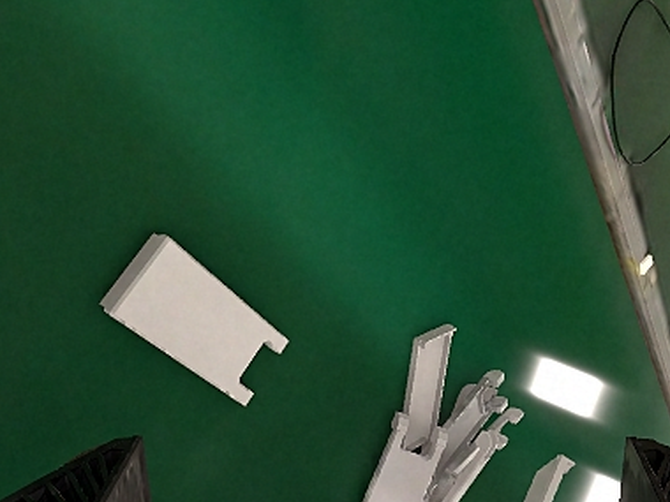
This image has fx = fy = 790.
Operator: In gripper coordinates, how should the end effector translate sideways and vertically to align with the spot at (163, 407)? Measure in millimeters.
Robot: left 106 millimetres; down 96 millimetres
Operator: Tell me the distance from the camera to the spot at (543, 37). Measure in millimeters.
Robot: about 533 millimetres
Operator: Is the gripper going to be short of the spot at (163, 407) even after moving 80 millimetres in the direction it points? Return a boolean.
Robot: true
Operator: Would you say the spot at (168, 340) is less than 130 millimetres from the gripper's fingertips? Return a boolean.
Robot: false
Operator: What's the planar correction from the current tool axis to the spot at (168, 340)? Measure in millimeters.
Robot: left 97 millimetres; down 56 millimetres
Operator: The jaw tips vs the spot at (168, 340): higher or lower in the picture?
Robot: lower
